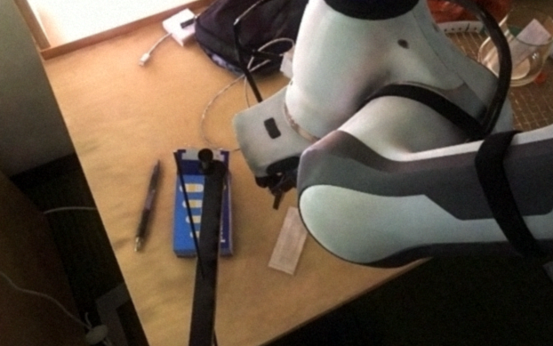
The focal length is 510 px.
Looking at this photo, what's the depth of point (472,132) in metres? ~0.331 meters.
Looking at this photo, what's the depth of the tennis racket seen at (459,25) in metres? ~0.861 meters.
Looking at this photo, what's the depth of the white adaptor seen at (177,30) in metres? ~0.844 meters.
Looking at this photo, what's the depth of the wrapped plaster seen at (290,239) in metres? ~0.693 meters.
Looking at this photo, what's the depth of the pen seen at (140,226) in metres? ~0.687 meters.
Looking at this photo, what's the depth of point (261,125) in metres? ~0.463 meters.
